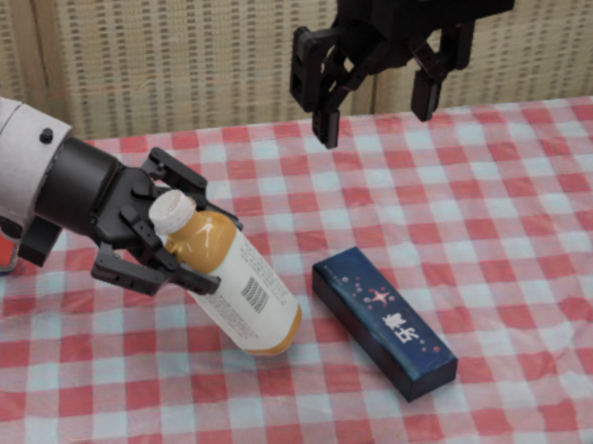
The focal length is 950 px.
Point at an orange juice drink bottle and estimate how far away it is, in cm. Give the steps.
Pixel: (261, 295)
Edge pixels: (199, 305), (259, 253)
Span in the image = √((259 - 199)² + (305 - 253)²) = 79 px
Real span ≈ 7.0 cm
Depth = focal length × real span / span in the image = 950 × 7.0 / 79 = 84.2 cm
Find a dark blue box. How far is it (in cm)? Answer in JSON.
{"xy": [435, 366], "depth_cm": 83.6}
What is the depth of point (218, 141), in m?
1.131
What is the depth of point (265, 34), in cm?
136.9
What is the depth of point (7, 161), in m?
0.772
